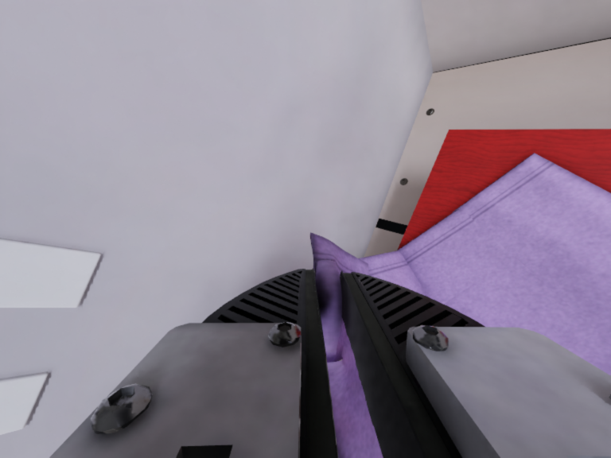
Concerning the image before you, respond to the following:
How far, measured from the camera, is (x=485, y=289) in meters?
0.203

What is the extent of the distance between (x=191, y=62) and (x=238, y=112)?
0.039m

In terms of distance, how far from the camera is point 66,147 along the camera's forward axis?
10.9 cm

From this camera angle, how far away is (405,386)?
0.045m

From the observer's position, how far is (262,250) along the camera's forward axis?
219 millimetres

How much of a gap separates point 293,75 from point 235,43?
2.27 inches

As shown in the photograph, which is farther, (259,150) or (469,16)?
(469,16)

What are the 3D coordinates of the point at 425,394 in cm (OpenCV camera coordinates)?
(2.4, 3.3, 4.3)

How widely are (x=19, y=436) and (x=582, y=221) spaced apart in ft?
1.362

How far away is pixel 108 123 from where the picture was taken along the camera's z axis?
11.8 centimetres

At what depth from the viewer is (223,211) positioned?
0.178 metres

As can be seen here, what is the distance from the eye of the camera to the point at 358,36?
0.797 feet

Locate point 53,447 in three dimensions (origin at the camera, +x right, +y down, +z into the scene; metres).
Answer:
(-0.157, 0.136, 0.135)

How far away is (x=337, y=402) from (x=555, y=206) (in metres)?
0.246

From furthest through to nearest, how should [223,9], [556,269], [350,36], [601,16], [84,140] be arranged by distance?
1. [601,16]
2. [350,36]
3. [556,269]
4. [223,9]
5. [84,140]

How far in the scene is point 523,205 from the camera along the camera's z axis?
20.4 centimetres

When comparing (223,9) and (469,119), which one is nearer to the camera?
(223,9)
